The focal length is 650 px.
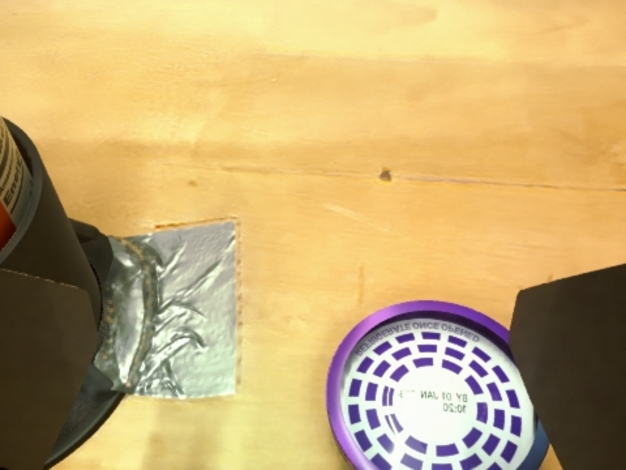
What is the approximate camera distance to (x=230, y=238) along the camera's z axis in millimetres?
244

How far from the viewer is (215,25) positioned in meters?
0.33

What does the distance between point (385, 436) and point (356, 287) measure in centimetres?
5.5

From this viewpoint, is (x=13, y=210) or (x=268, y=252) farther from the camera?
(x=268, y=252)

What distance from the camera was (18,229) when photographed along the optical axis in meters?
0.16

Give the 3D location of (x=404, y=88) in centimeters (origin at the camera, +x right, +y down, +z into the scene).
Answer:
(4.2, -6.7, 29.8)

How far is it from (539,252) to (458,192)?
3.9cm

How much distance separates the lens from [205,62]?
0.31 m

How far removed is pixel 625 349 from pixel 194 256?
181mm

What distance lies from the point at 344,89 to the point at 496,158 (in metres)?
0.08

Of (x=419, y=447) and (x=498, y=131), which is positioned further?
(x=498, y=131)

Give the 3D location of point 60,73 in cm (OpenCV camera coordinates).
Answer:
(-12.0, -7.6, 30.8)

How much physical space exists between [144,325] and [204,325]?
0.065 ft

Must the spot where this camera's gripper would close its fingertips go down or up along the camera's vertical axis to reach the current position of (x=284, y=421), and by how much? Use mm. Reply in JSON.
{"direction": "down", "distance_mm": 43}

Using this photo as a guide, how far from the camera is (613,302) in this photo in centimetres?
7.9

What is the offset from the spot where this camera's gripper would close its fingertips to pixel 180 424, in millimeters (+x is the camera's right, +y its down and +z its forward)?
(-39, 44, 84)

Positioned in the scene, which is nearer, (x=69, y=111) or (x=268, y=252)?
(x=268, y=252)

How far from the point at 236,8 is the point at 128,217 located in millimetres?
145

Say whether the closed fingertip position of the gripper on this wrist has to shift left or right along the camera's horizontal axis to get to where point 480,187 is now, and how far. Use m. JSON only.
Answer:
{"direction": "right", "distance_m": 0.068}

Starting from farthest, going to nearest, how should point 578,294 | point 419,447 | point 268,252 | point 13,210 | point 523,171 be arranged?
point 523,171 → point 268,252 → point 419,447 → point 13,210 → point 578,294

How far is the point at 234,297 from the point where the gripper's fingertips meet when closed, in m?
0.12

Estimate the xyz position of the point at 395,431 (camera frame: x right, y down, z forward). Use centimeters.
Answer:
(2.5, 5.8, 19.4)

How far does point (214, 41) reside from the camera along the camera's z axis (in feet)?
1.06

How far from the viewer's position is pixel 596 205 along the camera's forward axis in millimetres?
252

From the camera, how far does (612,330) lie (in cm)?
8.0

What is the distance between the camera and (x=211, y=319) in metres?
0.22

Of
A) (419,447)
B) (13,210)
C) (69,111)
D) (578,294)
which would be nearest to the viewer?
(578,294)
